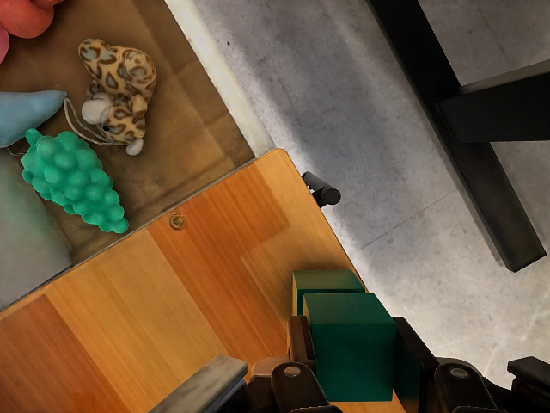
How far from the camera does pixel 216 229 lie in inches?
8.09

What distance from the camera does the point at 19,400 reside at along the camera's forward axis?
0.216 m

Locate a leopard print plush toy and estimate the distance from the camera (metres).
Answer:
[127,91], 0.256 metres

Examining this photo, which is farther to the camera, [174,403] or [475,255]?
[475,255]

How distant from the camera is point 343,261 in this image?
21.0 cm

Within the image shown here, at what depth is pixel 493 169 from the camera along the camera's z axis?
0.747 meters

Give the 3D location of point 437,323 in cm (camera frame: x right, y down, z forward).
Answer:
(31.5, 22.7, 82.6)

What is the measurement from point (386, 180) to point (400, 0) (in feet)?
0.989

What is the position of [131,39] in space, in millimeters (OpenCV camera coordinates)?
(-91, -106, 272)

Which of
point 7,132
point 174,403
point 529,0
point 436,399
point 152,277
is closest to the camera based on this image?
point 174,403

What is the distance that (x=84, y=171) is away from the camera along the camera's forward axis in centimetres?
26.8

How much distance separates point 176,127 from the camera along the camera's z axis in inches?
11.03

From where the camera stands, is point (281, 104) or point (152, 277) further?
point (281, 104)

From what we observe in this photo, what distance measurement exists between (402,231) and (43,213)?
0.640 metres

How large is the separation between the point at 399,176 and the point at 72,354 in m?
0.668

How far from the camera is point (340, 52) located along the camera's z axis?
2.444 feet

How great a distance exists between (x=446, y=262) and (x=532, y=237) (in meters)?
0.153

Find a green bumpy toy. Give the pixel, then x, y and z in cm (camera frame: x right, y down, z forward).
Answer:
(81, 179), at (-12.0, -1.7, 26.4)

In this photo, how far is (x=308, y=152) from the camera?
77.0 cm
